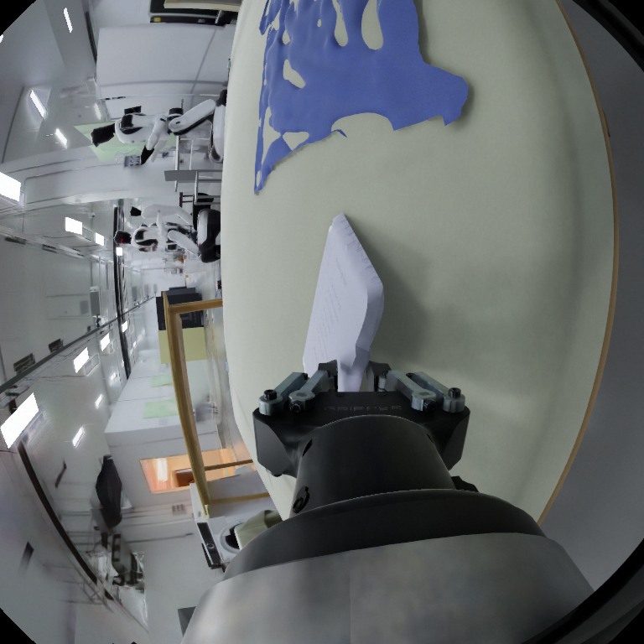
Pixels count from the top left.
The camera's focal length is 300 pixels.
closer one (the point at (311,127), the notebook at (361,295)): The notebook at (361,295)
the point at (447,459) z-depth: 10 centimetres
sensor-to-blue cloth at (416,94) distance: 16 centimetres
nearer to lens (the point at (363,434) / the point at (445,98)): The point at (363,434)
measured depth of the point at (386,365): 19 centimetres
